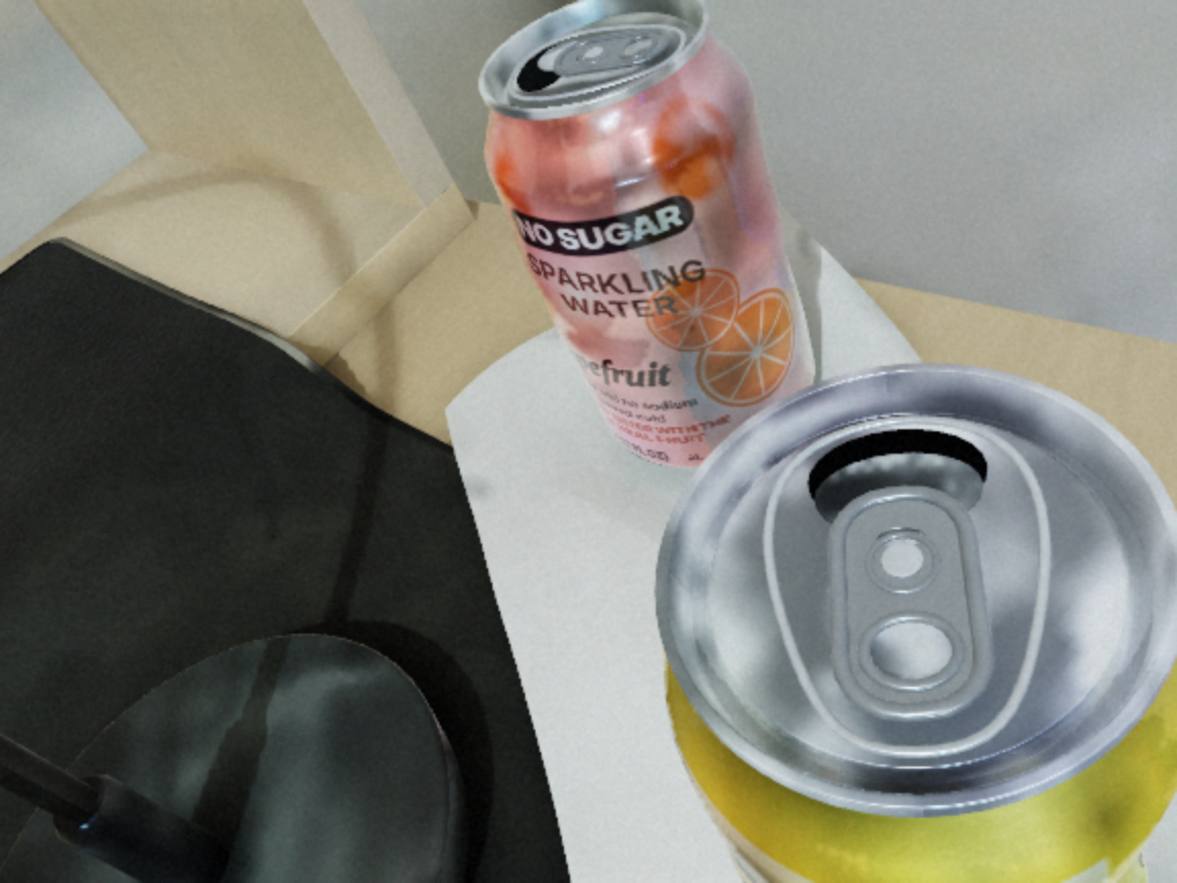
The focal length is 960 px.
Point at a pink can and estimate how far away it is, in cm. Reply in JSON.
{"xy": [628, 99], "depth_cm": 19.9}
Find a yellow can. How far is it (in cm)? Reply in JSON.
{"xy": [977, 540], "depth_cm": 10.2}
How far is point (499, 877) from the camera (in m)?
0.22
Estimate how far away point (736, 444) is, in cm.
11.8
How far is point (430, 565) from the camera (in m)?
0.29
